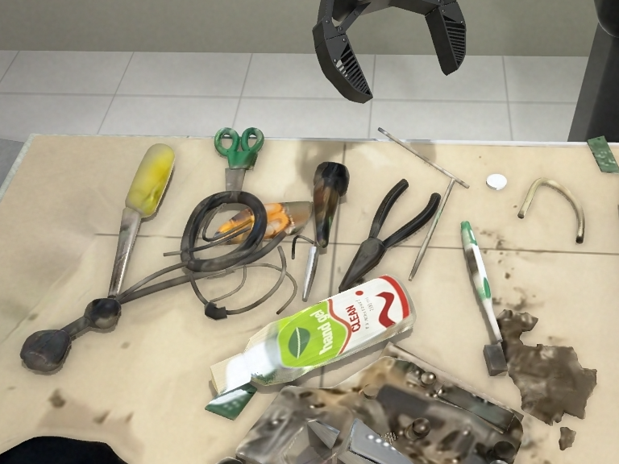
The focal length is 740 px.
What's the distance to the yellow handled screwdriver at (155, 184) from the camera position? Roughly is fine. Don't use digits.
Seventy-nine centimetres.

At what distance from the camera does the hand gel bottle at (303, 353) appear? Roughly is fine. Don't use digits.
Sixty-four centimetres.

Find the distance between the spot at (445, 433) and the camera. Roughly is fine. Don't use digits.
Sixty centimetres.

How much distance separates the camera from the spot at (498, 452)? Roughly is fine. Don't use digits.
Fifty-eight centimetres.

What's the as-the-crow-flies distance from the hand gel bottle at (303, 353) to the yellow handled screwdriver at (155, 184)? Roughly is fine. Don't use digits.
Twenty-seven centimetres.

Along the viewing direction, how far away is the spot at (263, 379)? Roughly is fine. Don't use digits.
Sixty-four centimetres.

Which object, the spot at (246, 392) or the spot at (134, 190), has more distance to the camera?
The spot at (134, 190).

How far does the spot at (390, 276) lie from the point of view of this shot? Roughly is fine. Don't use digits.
Sixty-eight centimetres.

